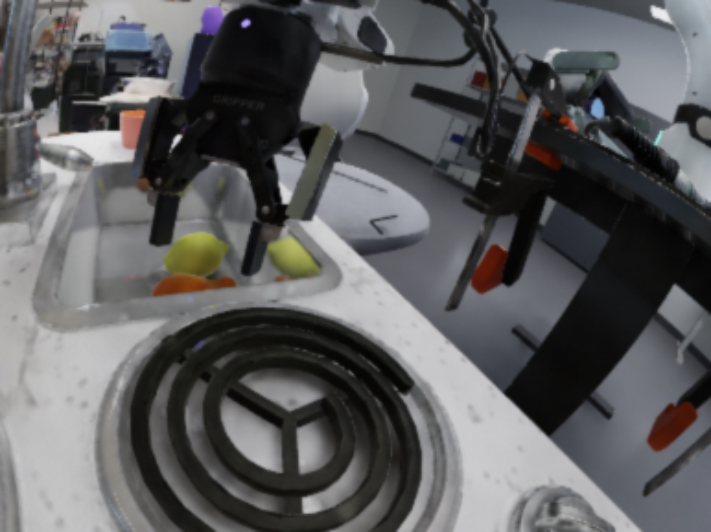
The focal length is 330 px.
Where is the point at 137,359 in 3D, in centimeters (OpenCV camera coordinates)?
(-7.8, 3.2, 9.6)

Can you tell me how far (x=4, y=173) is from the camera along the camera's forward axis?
0.374 feet

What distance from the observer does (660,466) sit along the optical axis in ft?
2.47

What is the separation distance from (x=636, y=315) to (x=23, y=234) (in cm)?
46.9

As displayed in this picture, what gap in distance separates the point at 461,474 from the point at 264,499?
68mm

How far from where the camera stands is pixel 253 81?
6.58 inches

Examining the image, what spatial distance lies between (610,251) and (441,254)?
162.3 centimetres

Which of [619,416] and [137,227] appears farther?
[619,416]

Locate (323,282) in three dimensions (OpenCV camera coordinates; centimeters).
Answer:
(-1.9, 1.0, 19.4)

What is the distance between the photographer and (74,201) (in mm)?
182

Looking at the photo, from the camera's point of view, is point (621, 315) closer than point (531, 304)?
Yes

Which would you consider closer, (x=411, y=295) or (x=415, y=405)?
(x=415, y=405)

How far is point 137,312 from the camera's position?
12.7 centimetres

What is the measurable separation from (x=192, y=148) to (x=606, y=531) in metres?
0.29

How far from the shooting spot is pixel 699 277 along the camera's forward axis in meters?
0.18

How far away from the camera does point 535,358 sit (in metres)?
0.31

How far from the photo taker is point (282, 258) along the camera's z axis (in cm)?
24.7
